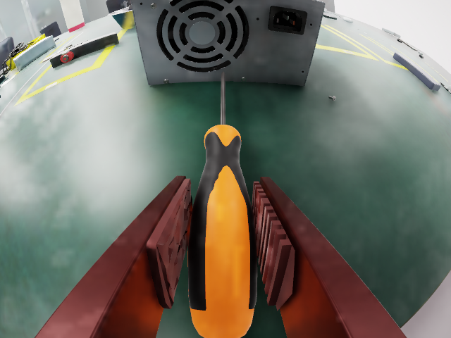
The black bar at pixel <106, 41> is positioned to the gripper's left.
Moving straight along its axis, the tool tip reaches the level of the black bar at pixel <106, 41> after 0.24 m.
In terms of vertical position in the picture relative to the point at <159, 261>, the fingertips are further up.
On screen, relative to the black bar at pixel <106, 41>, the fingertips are lower.
